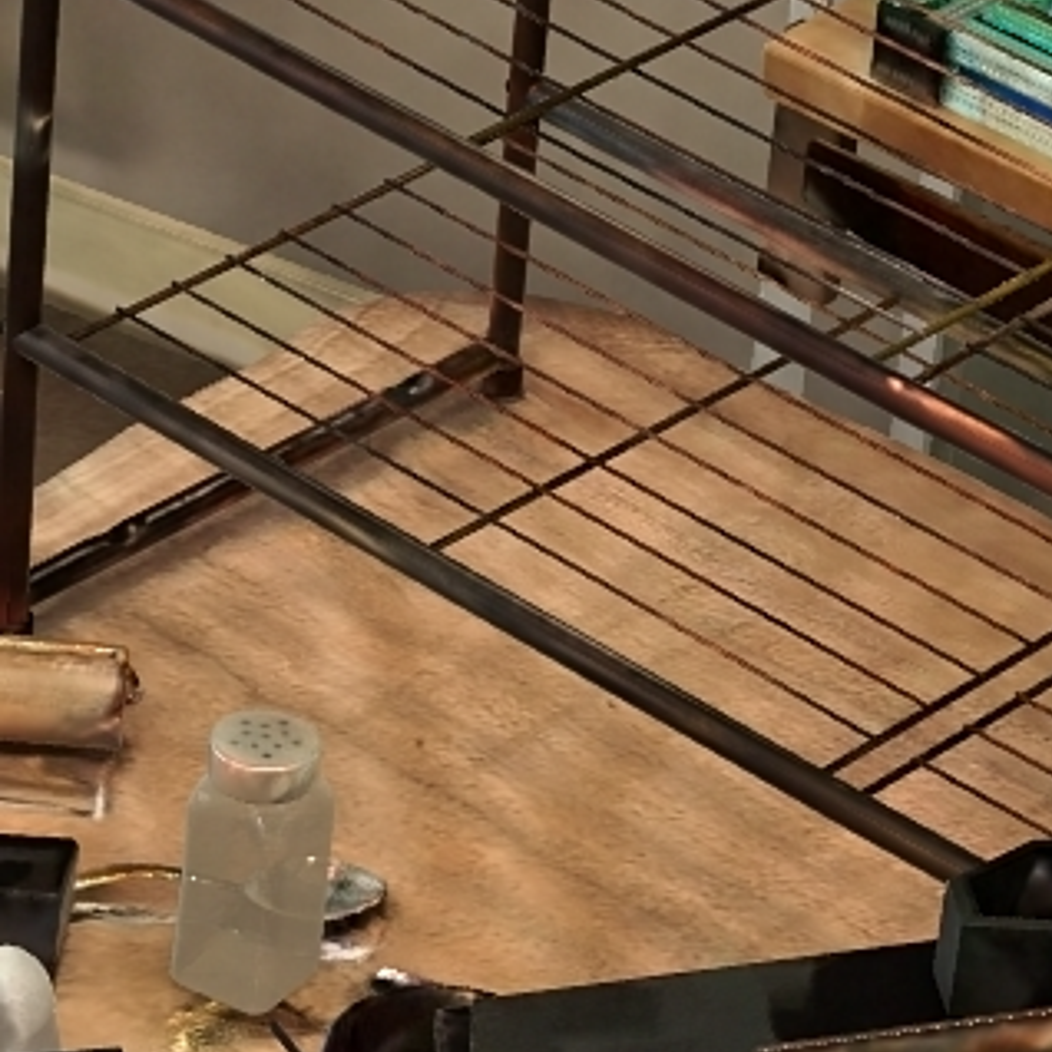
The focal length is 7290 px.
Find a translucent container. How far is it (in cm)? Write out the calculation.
Location: (279, 918)
Endpoints: (182, 884), (327, 898)
Span in pixels = sqrt((327 - 182)**2 + (898 - 884)**2) = 146 px
True span ~ 5.4 cm
Distance = focal length * true span / span in pixels = 7290 * 5.4 / 146 = 269.6 cm
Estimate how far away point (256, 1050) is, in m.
2.636
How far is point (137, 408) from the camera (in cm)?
272.9
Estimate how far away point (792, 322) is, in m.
2.501
